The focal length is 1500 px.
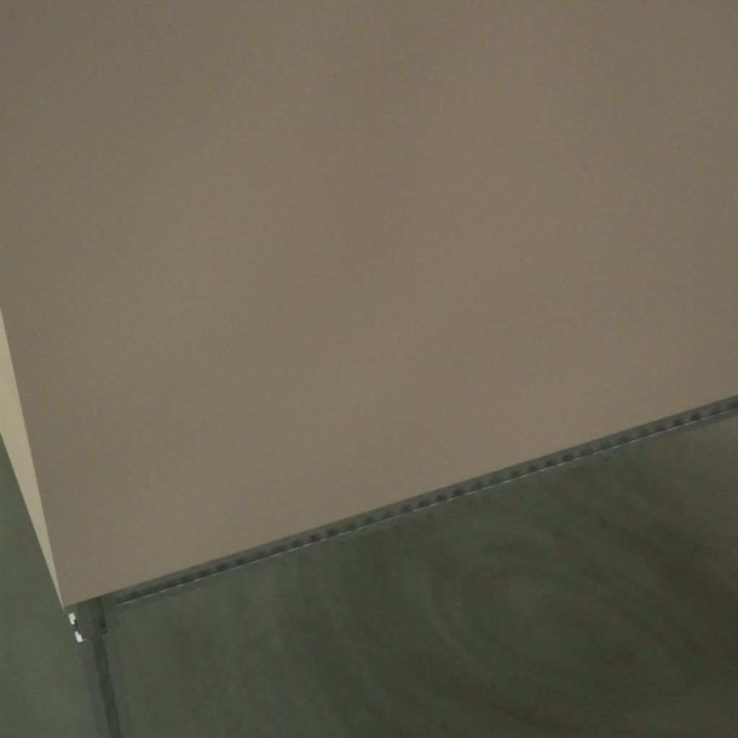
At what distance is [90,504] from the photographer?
106.7 cm

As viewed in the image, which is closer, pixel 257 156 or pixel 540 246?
pixel 257 156

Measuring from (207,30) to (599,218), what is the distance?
35.5 centimetres

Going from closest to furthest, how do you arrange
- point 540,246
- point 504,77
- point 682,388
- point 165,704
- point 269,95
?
point 269,95 → point 504,77 → point 540,246 → point 682,388 → point 165,704

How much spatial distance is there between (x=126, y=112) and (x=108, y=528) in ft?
1.113

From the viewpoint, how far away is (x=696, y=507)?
2185mm

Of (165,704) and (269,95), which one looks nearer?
(269,95)

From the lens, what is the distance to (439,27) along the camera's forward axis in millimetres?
936

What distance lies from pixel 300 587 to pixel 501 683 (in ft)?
1.023

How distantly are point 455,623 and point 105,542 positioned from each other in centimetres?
100.2

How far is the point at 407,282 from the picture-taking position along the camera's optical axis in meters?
1.058

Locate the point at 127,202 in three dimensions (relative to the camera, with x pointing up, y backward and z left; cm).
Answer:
(10.2, -92.2, 14.8)

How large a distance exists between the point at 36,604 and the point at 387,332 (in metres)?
1.132

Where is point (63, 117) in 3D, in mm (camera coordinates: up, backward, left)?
(145, -869, 176)

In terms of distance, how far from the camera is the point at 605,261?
1.126m

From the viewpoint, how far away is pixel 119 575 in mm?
1124

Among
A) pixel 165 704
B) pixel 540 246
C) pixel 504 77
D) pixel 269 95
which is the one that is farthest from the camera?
pixel 165 704

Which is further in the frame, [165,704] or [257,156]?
[165,704]

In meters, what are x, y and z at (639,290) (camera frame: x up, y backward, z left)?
(0.060, -1.162, -0.209)

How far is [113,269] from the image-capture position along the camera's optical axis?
949 millimetres

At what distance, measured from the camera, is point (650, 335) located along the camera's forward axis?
1.200m

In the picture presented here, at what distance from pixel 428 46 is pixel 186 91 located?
158 mm

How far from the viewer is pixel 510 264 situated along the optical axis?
1088 mm
